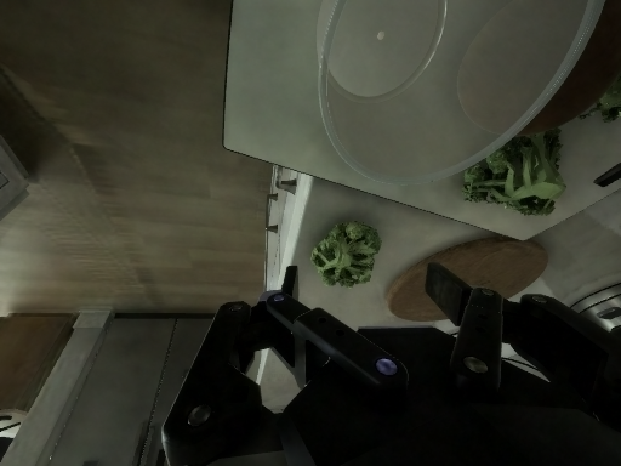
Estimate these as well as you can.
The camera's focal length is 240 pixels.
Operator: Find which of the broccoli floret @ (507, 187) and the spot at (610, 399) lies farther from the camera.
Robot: broccoli floret @ (507, 187)
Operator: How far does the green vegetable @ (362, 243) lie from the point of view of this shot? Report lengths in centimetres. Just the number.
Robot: 19.3
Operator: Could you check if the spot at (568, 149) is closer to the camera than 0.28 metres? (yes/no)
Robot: yes
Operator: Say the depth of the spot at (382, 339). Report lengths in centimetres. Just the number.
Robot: 9.0
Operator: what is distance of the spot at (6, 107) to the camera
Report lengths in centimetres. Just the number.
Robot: 92.7
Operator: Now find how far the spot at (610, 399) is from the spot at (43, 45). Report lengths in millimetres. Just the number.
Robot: 1393
